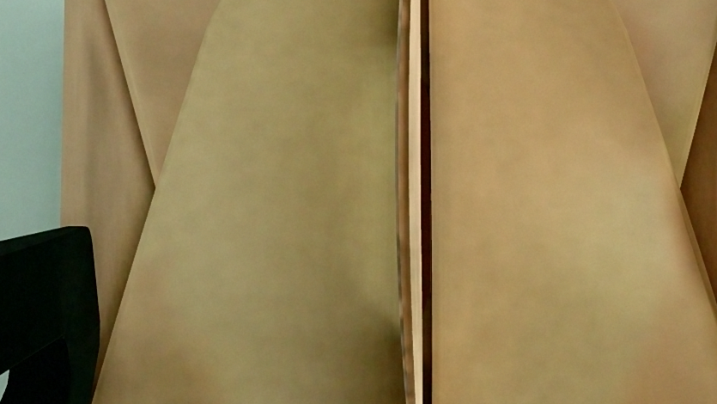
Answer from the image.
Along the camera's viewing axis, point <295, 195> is 6in out.
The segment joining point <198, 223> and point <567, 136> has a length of 2in.
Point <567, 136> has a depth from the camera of 6in.
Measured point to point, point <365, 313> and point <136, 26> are 2in apart.
